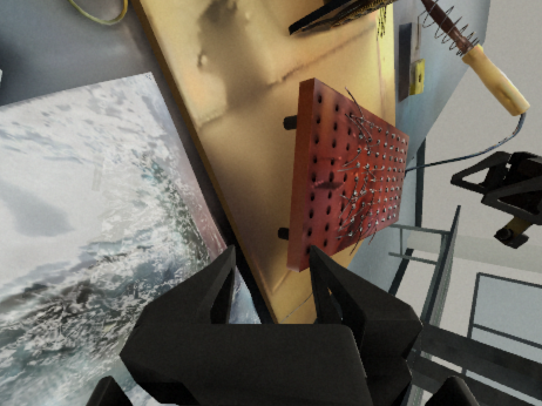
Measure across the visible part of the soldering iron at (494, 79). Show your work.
Physical span ~ 14.8 cm
Edge pixels: (467, 49), (524, 112)
Span in pixels = sqrt((524 - 467)**2 + (112 - 49)**2) = 85 px
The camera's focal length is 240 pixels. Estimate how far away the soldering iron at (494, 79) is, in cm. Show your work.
Depth = focal length * physical span / span in pixels = 240 * 14.8 / 85 = 41.8 cm
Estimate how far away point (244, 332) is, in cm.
7.3
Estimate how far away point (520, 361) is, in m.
0.504
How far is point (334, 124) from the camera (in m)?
0.209
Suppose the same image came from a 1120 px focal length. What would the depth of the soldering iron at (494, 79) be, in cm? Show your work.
Depth = focal length * physical span / span in pixels = 1120 * 14.8 / 85 = 195.0 cm
